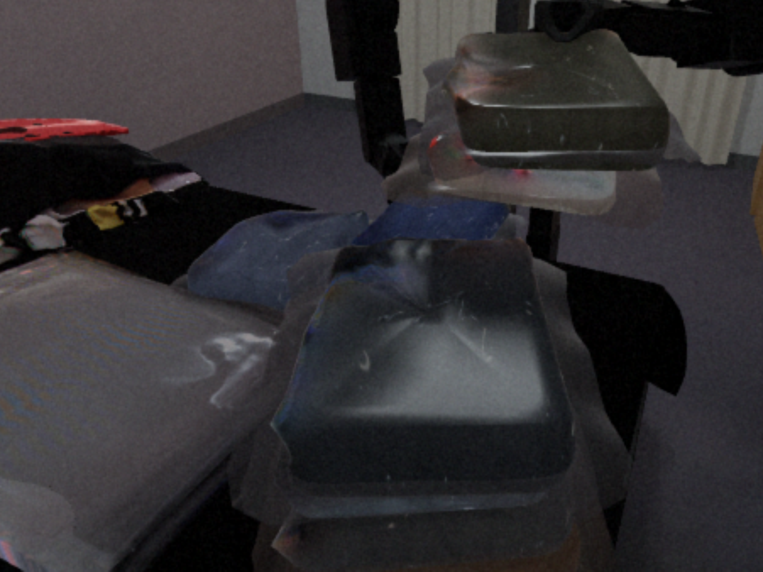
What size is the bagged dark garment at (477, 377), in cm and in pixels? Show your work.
Physical size ≈ 20.1 cm
Opposite edges: (262, 381), (595, 376)
Size in the image = sqrt((595 - 262)^2 + (381 - 376)^2) = 333 px
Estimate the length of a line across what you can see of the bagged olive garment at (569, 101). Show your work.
Physical size ≈ 19.4 cm
Opposite edges: (424, 109), (661, 96)
Size in the image = sqrt((661 - 424)^2 + (109 - 96)^2) = 237 px
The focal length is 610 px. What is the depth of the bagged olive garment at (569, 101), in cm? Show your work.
Depth = focal length * physical size / size in the image = 610 * 19.4 / 237 = 49.9 cm
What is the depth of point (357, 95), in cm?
113.0
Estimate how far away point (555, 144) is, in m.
0.423
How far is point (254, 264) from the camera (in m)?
0.716
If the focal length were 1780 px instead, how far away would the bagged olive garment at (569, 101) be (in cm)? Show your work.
Depth = focal length * physical size / size in the image = 1780 * 19.4 / 237 = 145.7 cm
